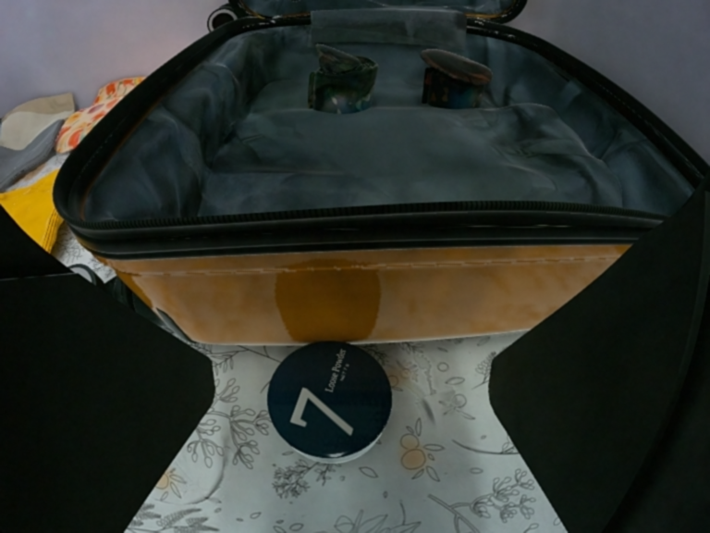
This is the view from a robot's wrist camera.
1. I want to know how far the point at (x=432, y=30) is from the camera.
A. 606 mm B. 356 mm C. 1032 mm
B
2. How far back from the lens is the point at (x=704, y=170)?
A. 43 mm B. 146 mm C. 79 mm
B
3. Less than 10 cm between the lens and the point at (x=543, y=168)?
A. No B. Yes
A
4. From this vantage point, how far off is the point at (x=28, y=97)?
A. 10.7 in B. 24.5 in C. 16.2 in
C
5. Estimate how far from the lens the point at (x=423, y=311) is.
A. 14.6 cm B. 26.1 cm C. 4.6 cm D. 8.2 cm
A
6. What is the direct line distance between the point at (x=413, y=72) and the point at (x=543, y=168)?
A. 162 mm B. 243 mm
B
